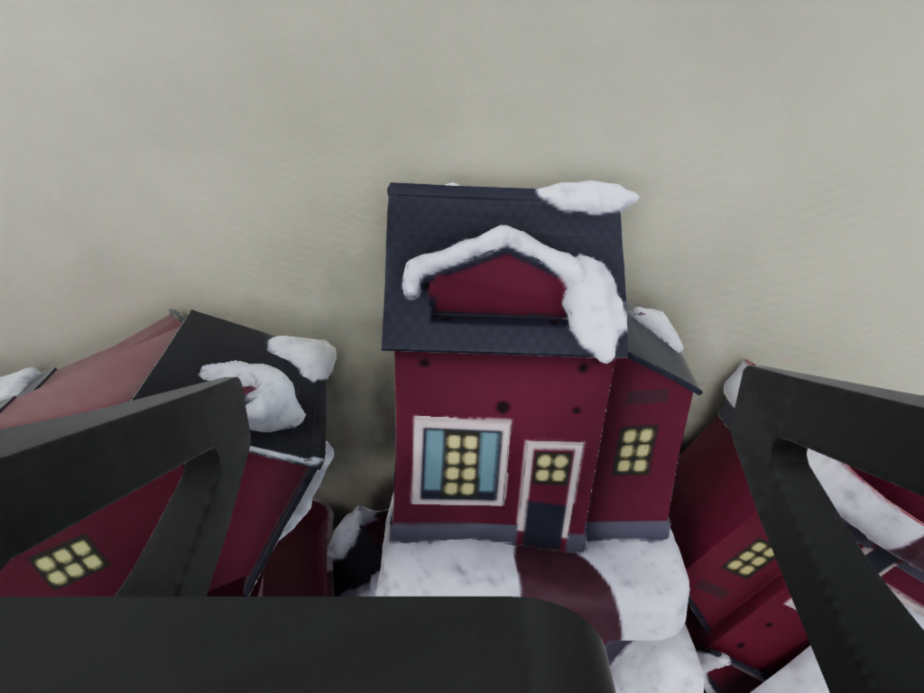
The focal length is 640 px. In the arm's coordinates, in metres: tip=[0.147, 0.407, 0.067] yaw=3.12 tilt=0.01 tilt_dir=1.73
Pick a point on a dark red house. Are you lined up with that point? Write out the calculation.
Dark red house: pixel (488, 500)
Where the gripper would land: (481, 302)
Offset right in the picture ≈ 0.003 m
Offset up in the picture ≈ -0.057 m
Picture right, in the arm's axes = (cos(yaw), sin(yaw)) = (cos(3.12), sin(3.12)) = (-1.000, 0.022)
Picture up, in the arm's axes = (-sin(yaw), cos(yaw)) = (-0.022, -1.000)
Move = offset right · picture right + offset up · picture up = 0.003 · (-1.000, 0.022) + (-0.057) · (-0.022, -1.000) = (-0.002, 0.057) m
Goal = tip + move = (0.147, 0.407) + (-0.002, 0.057) = (0.145, 0.464) m
Distance to move = √((-0.002)² + 0.057²) = 0.057 m
Lined up (within 0.02 m)? 0.057 ≥ 0.02, so no
